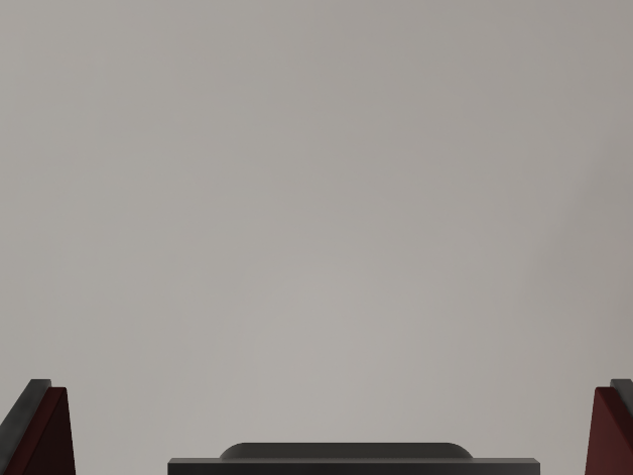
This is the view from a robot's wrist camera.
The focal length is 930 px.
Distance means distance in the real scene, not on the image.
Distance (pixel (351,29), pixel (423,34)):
38 millimeters
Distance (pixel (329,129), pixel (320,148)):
10 millimeters
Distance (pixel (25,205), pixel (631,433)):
423 millimeters
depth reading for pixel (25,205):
511 millimeters
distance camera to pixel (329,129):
429 millimeters
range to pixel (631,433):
148 millimeters
